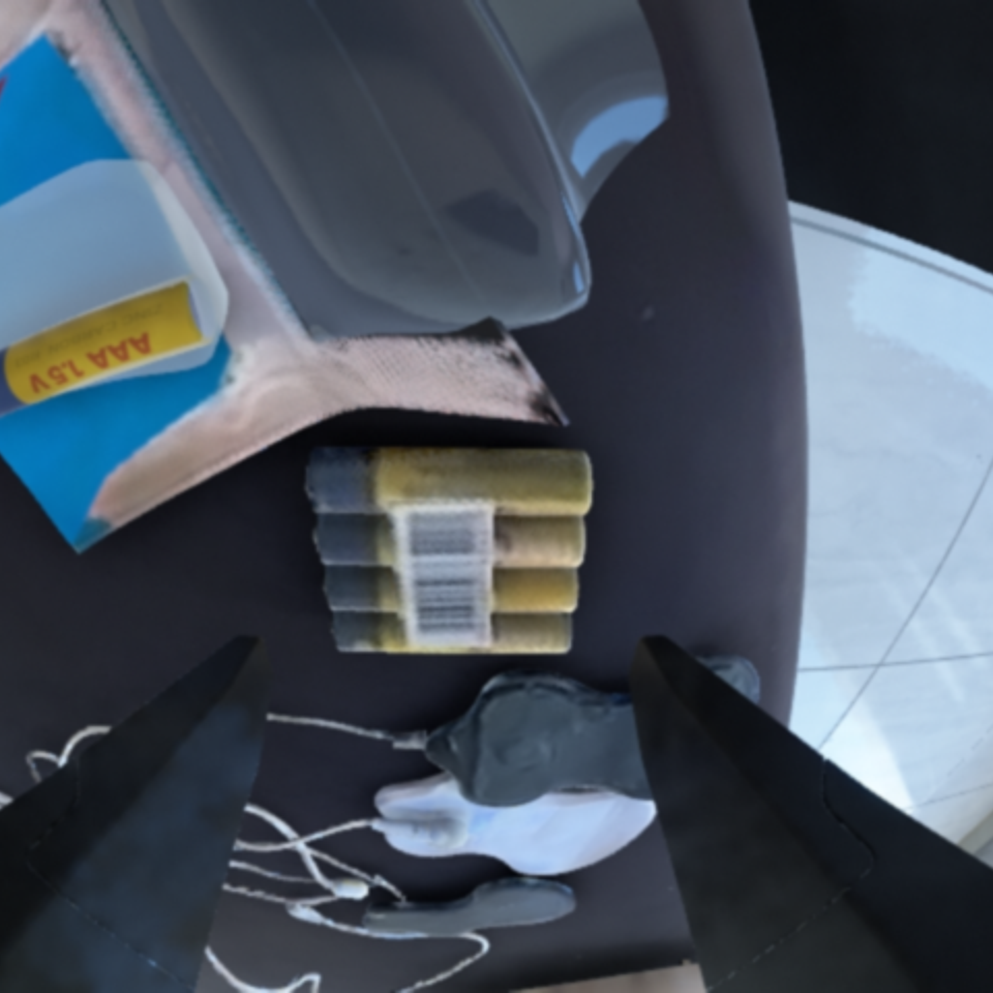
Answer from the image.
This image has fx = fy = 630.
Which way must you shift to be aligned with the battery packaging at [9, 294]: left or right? left
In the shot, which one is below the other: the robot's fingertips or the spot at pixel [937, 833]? the spot at pixel [937, 833]
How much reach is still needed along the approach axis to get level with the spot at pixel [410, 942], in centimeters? 1.9 centimeters
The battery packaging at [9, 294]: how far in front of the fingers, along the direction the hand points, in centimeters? 1.5 centimeters
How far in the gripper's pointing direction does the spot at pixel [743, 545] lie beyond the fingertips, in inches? 1.2 inches
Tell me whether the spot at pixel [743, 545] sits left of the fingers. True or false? false
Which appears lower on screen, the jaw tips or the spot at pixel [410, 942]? the spot at pixel [410, 942]
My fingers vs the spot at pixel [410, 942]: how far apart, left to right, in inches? left by 0.7 inches
